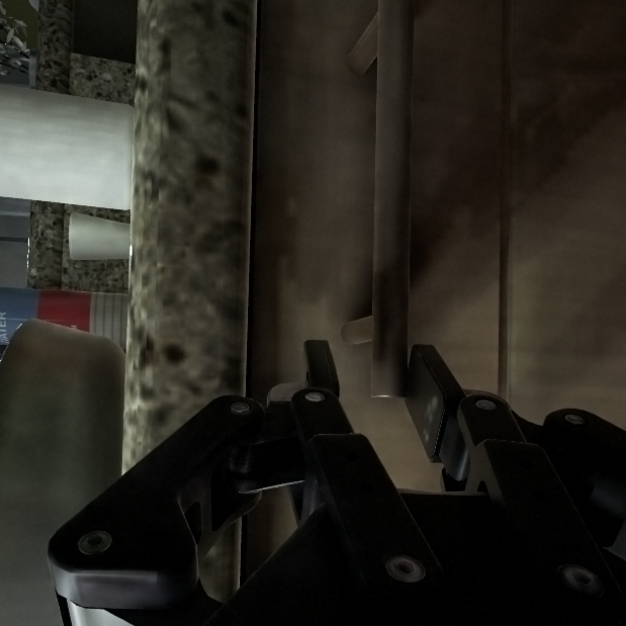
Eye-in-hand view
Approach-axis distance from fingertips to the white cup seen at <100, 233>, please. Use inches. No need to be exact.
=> 15 in.
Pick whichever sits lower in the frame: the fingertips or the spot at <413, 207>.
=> The fingertips.
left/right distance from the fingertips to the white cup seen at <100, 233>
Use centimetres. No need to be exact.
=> Left 22 cm.
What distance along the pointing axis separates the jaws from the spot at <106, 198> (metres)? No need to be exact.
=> 0.30 m.
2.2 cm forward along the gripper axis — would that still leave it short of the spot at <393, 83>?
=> Yep.
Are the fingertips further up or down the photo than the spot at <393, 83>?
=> Down.
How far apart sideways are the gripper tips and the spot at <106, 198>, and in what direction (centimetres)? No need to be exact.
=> Left 18 cm.
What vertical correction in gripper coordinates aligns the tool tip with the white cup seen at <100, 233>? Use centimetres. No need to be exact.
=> Down 4 cm.
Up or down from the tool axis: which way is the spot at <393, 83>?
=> Up.
